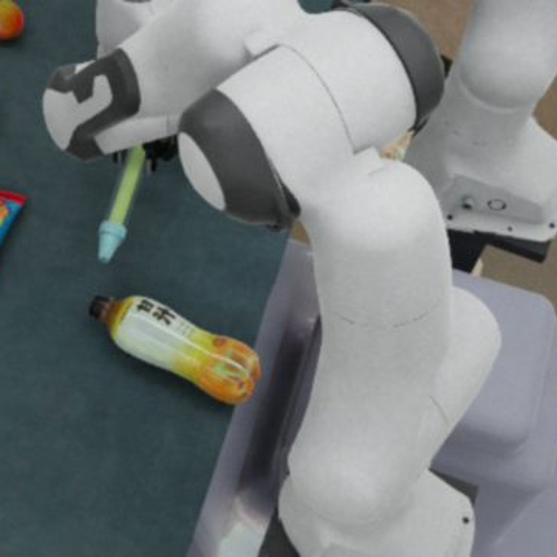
Range to the long toy? (in feet)
Answer: 5.3ft
The drink bottle at [203, 353]: how wide? (in feet)
Answer: 0.2ft
What's the real length of the drink bottle at [203, 353], longest dimension? (in feet)
Answer: 0.6ft
distance the drink bottle at [203, 353] and the long toy at [115, 215]
(in feet)
Answer: 0.7ft
